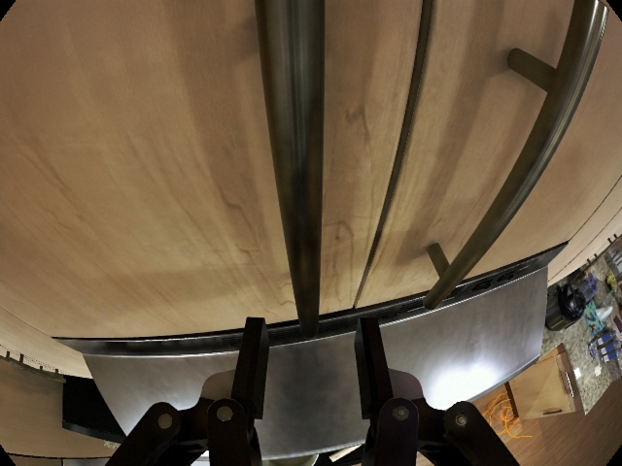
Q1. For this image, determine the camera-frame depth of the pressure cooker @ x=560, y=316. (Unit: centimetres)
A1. It's 92.9 cm away.

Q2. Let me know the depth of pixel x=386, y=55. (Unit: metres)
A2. It's 0.066 m away.

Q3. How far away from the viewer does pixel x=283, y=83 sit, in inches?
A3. The depth is 1.6 in.

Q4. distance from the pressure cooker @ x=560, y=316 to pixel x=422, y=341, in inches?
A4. It's about 58.2 in.

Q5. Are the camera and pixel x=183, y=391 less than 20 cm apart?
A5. no

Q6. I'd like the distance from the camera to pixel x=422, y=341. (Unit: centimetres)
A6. Estimated at 27.7 cm.

